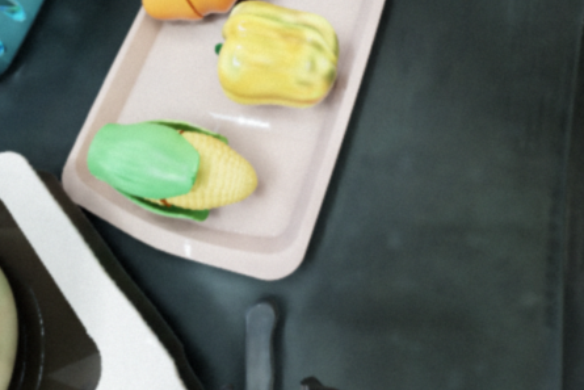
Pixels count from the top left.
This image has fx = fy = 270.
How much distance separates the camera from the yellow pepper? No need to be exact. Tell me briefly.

12 cm or so.

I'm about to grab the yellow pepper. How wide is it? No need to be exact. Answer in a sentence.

I'd say 6 cm.

